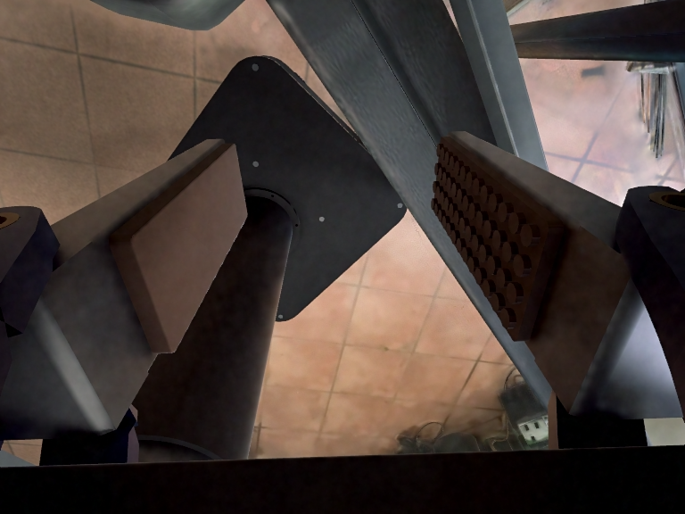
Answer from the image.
Estimate the distance from the camera to point [386, 171]. Roughly is fine. -> The camera is 20cm from point [386, 171].
What's the distance to point [476, 53] from the camera position? Roughly is fine. -> Roughly 16cm.
Which is nearer to us in this shot, point [409, 168] or point [194, 325]? -> The closer one is point [409, 168].
Estimate how far point [476, 53] lies from point [409, 168] in the physical scene. Roughly is fine. -> Best guess: 6cm.
How far is point [250, 175] away from point [194, 325]? Roughly is fine. -> It comes to 46cm.
What distance separates point [250, 175] from the camera? Roughly is fine. -> The depth is 80cm.
